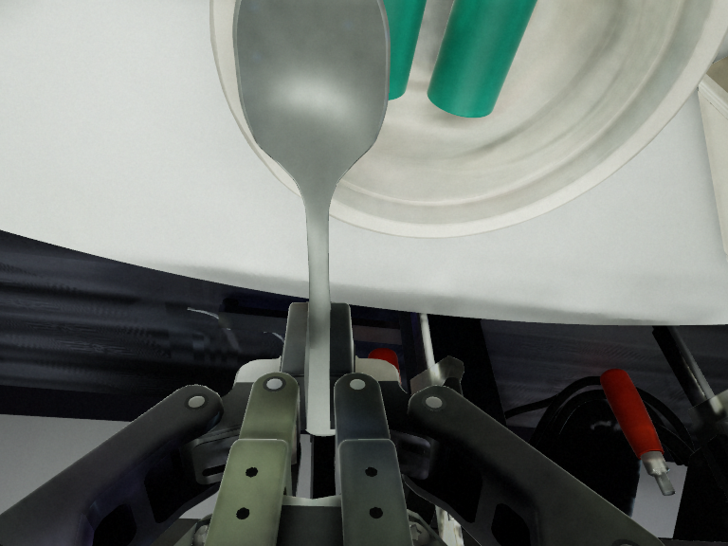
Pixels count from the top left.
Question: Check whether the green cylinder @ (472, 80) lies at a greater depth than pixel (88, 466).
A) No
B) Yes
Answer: B

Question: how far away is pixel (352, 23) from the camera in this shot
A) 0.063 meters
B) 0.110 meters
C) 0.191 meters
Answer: B

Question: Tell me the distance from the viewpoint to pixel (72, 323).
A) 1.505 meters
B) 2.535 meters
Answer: A

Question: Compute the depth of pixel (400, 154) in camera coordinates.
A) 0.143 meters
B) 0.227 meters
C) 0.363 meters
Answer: B

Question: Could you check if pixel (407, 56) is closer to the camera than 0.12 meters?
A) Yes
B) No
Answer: B

